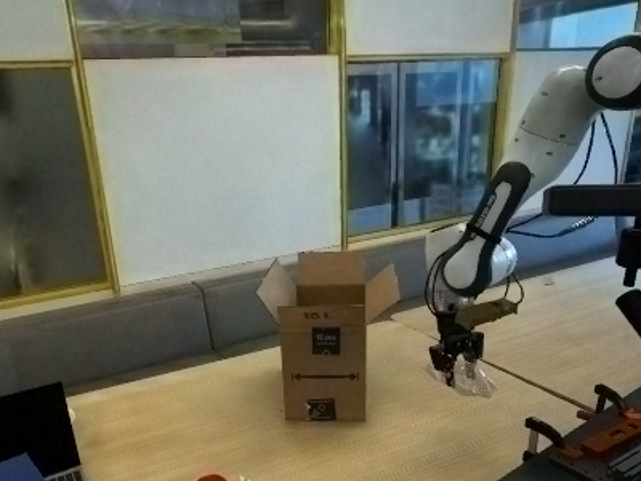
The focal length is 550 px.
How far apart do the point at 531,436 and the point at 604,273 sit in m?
1.742

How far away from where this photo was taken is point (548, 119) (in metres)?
0.999

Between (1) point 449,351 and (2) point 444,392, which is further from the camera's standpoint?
(2) point 444,392

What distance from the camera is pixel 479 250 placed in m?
1.045

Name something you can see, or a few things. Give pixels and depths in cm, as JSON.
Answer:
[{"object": "clear air pillow", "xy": [471, 379], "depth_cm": 119.2}, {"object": "brown carton box", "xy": [311, 319], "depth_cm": 127.7}]

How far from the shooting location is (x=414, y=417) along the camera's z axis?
4.519 ft

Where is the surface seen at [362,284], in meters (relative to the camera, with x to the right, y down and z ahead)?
(0.118, 0.140, 1.620)

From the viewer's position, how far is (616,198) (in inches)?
22.13

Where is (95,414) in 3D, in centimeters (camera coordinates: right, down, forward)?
(-62.0, 48.0, 139.8)

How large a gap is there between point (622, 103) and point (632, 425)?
596mm

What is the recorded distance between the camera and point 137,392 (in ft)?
5.000

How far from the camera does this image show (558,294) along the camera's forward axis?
2.302 m

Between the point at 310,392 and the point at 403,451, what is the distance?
0.265 metres

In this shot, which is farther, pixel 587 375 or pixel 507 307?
pixel 587 375

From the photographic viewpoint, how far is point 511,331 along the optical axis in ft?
6.346

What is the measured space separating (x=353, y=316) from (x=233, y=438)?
42.3 cm

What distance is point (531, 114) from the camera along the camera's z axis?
102.2 cm
